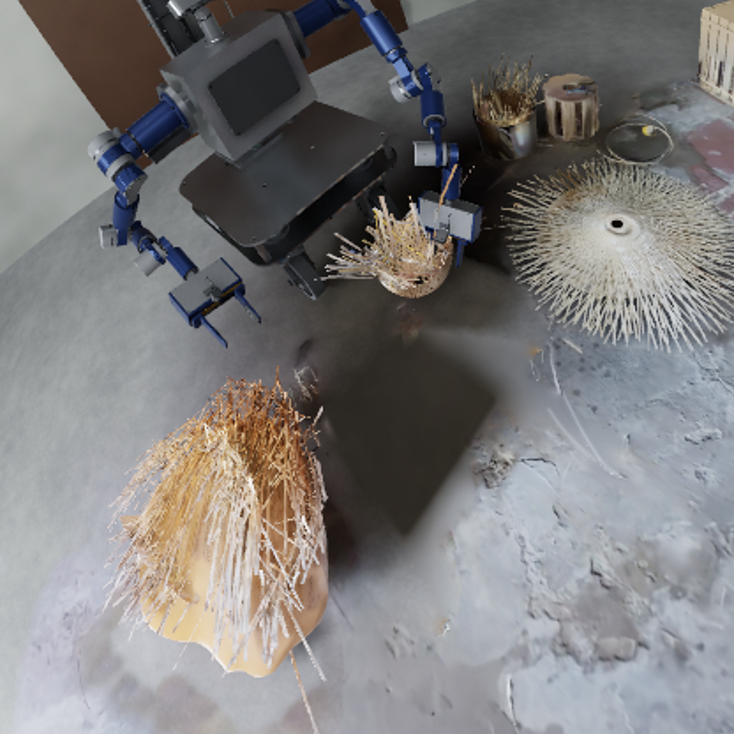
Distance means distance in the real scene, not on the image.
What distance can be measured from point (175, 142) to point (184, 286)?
357mm

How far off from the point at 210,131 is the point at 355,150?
39.0 centimetres

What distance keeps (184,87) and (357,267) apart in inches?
24.37

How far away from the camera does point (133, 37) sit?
6.486 feet

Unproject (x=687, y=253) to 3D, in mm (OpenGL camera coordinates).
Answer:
(881, 318, -1269)

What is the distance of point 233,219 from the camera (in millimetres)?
1367

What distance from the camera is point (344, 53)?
2.45m

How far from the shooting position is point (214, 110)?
43.92 inches

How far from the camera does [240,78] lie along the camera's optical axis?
1.10 metres

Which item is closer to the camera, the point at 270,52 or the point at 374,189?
the point at 270,52

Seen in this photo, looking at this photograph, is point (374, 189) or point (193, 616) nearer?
point (193, 616)

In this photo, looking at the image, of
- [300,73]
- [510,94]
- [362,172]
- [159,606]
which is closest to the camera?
[159,606]

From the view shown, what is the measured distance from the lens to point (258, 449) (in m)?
1.12

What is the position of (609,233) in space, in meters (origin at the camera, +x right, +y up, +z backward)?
(0.669, 0.373, -1.344)

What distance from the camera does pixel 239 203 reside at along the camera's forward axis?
1.40 meters

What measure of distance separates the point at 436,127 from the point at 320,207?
40.3cm

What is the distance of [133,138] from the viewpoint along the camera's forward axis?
3.564 ft
